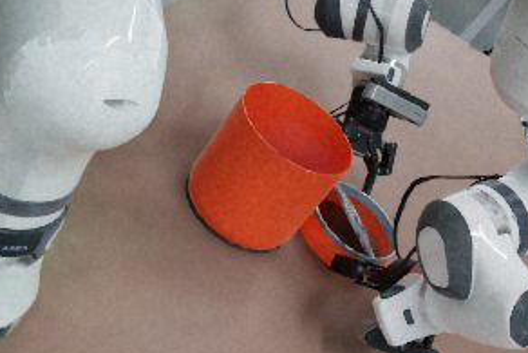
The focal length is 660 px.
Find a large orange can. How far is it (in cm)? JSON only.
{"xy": [263, 190], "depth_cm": 87.4}
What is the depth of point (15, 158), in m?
0.49
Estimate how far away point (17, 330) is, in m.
0.70
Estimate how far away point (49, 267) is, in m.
0.77
